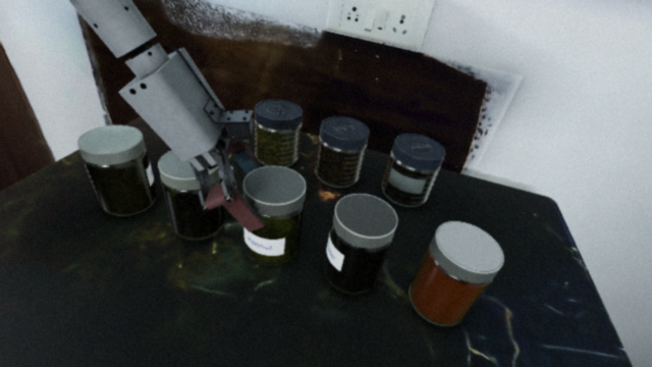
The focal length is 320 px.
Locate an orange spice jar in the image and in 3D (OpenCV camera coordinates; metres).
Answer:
[455, 300], at (0.148, 0.133, 0.364)

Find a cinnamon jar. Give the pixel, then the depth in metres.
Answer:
[129,193], 0.455 metres

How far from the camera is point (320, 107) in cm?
87.8

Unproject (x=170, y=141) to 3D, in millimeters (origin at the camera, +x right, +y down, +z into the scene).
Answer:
(-146, -40, 300)

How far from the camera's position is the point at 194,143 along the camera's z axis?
0.303 metres

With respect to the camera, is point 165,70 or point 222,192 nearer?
point 165,70

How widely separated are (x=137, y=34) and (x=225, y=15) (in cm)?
62.8

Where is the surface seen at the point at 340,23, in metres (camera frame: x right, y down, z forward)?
(0.034, -0.367, 0.735)

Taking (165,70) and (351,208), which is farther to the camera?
(351,208)

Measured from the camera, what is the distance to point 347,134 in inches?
21.93

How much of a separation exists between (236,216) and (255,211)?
0.021 meters

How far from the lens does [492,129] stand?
0.779 m

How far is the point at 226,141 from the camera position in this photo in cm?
36.0

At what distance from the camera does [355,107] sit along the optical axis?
84.8 centimetres

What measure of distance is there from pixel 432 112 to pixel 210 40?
617 millimetres

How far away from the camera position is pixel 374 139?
88.3cm

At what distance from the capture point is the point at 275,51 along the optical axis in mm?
826

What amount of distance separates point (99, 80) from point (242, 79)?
1.767 ft

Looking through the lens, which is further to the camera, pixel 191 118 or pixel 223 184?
pixel 223 184

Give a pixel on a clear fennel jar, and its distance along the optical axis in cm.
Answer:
(277, 239), 39.6 cm
